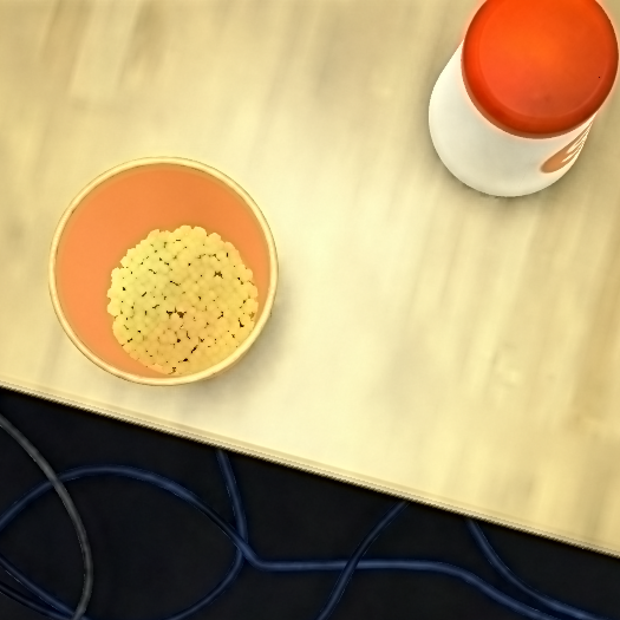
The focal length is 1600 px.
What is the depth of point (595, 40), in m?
0.287
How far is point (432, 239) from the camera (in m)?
0.339
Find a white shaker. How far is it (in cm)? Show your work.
Location: (500, 90)
Edge pixels: (454, 54), (592, 123)
Apparent span = sqrt((592 - 454)^2 + (123 - 54)^2) = 154 px
Real span ≈ 2.9 cm
Distance from the camera = focal length * real span / apparent span = 1600 * 2.9 / 154 = 30.1 cm
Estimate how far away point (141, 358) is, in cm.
32.9
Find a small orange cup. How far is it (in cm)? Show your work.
Location: (83, 259)
Edge pixels: (47, 271), (278, 271)
Apparent span = 278 - 47 = 231 px
Real span ≈ 4.1 cm
Distance from the camera = focal length * real span / apparent span = 1600 * 4.1 / 231 = 28.4 cm
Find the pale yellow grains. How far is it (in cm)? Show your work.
Location: (227, 278)
Edge pixels: (198, 310), (224, 243)
Apparent span = sqrt((224 - 198)^2 + (310 - 243)^2) = 72 px
Real span ≈ 1.5 cm
Distance from the camera = focal length * real span / apparent span = 1600 * 1.5 / 72 = 33.3 cm
